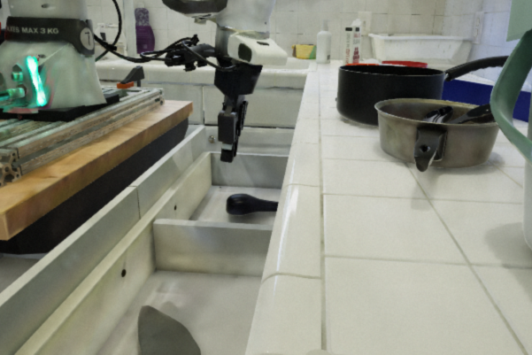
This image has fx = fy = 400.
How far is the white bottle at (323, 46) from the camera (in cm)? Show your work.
True size ~ 18.9 cm
Endpoints: (323, 63), (325, 19)
Size in the image = sqrt((325 - 323)**2 + (63 - 19)**2) = 44 px
Distance = focal length * true size / size in the image = 400 * 18.9 / 44 = 171.8 cm
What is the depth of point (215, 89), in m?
1.48
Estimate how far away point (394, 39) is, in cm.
154.0
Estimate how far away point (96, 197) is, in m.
0.59
